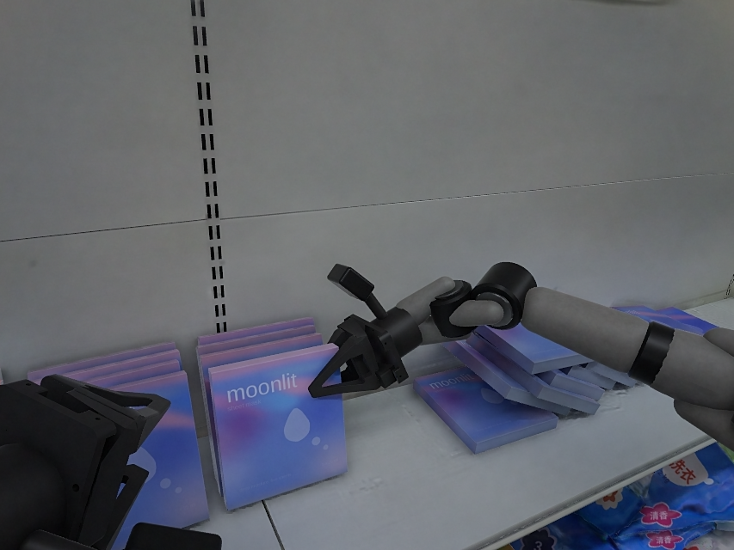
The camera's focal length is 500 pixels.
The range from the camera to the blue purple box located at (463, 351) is 0.735 metres.
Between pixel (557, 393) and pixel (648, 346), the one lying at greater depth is pixel (557, 393).
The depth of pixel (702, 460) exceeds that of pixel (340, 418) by 0.440 metres.
